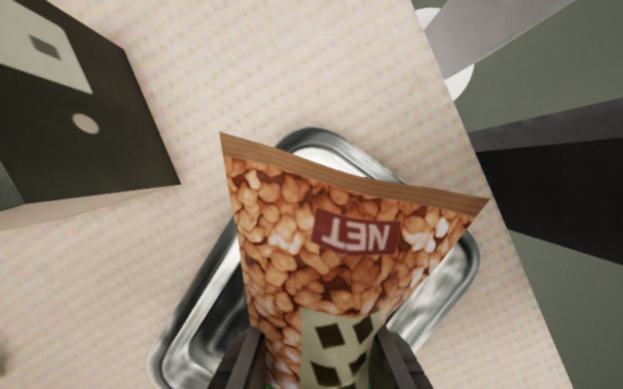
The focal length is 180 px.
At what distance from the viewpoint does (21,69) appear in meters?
0.077

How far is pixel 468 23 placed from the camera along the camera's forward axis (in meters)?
0.272

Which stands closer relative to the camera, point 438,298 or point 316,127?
point 316,127

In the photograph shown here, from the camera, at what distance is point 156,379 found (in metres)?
0.154

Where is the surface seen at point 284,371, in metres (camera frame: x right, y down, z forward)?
(-0.010, 0.063, 0.064)

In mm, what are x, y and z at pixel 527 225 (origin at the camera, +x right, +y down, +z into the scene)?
(315, 45, 263)

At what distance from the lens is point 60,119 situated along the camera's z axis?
0.085 meters

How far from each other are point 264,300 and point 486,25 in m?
0.426

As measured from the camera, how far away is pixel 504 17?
23.3cm

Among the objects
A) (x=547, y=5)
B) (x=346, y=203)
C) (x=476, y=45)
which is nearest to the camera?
(x=346, y=203)

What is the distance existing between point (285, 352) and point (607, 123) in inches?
13.98

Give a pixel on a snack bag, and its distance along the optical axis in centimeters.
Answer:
(322, 286), 5.4 centimeters

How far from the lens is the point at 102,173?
94mm

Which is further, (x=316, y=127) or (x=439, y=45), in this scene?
(x=439, y=45)

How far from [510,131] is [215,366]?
518 mm

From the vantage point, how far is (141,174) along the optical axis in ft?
0.379

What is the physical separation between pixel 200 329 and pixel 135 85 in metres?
0.209

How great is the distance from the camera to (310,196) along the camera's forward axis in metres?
0.061
